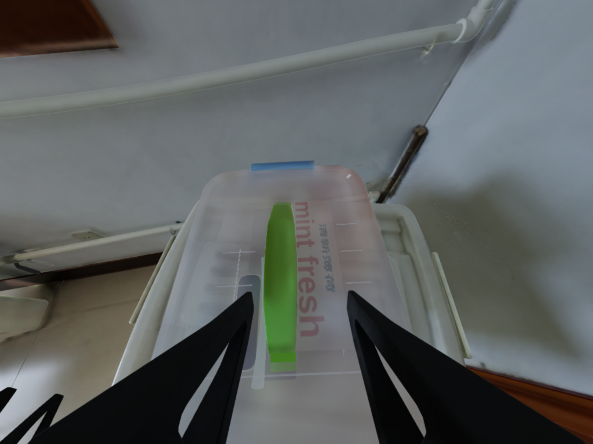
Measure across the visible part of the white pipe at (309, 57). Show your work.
True size ≈ 85.9 cm
Edge pixels: (49, 113), (486, 20)
Size in the image = sqrt((486 - 49)^2 + (113 - 20)^2) = 447 px
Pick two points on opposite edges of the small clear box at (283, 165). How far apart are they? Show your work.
True size ≈ 8.2 cm
Edge pixels: (250, 168), (314, 164)
Size in the image = sqrt((314 - 250)^2 + (168 - 164)^2) = 64 px
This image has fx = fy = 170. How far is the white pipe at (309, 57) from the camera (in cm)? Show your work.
Depth = focal length * true size / size in the image = 170 * 85.9 / 447 = 32.7 cm
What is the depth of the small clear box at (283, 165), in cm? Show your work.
Depth = focal length * true size / size in the image = 170 * 8.2 / 64 = 21.8 cm
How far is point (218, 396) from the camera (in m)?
0.072
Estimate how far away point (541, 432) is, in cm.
3.2
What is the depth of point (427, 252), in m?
0.323
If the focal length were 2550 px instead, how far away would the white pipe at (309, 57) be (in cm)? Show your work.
Depth = focal length * true size / size in the image = 2550 * 85.9 / 447 = 490.0 cm
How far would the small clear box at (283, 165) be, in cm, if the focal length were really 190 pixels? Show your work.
Depth = focal length * true size / size in the image = 190 * 8.2 / 64 = 24.3 cm
